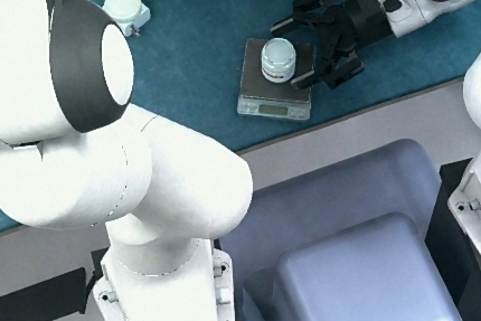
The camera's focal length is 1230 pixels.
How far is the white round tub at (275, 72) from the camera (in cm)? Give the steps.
Physical size ≈ 6.4 cm
Edges: (278, 38), (278, 82)
Size in pixels = 82 - 38 = 44 px
Distance from the camera = focal length × physical size / size in pixels = 1230 × 6.4 / 44 = 178.9 cm
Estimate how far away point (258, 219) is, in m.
2.099
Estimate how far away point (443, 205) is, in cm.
183.0
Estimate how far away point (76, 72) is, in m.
0.972
